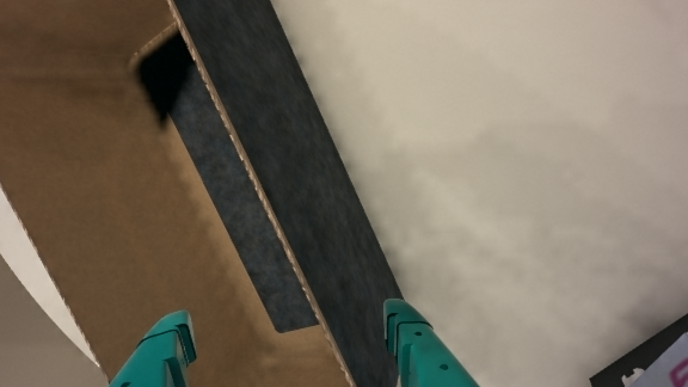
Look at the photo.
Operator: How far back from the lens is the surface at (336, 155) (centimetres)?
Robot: 20.2 cm
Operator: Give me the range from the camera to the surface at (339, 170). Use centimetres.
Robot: 19.9 cm
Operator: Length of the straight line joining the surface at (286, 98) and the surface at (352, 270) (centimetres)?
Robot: 8.5 cm
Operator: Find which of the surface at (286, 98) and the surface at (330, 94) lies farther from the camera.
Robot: the surface at (330, 94)
